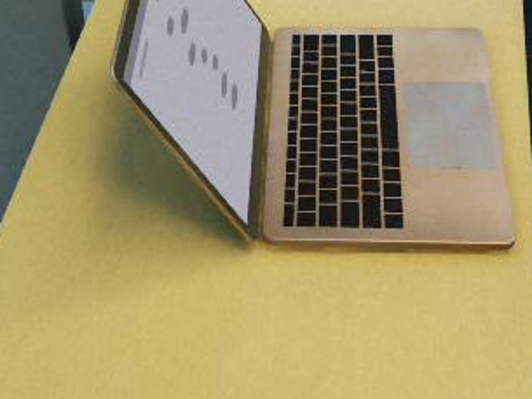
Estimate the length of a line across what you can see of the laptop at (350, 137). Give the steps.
True size: about 21.3 cm
Endpoints: (267, 136), (500, 139)
Apparent size = sqrt((500 - 267)^2 + (139 - 136)^2) = 233 px
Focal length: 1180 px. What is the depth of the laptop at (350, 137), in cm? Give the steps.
Distance from the camera = focal length * true size / apparent size = 1180 * 21.3 / 233 = 107.9 cm
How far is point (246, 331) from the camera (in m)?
0.935
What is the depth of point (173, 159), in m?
1.097
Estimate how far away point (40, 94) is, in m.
1.452
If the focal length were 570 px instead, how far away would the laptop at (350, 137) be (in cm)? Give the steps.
Distance from the camera = focal length * true size / apparent size = 570 * 21.3 / 233 = 52.1 cm
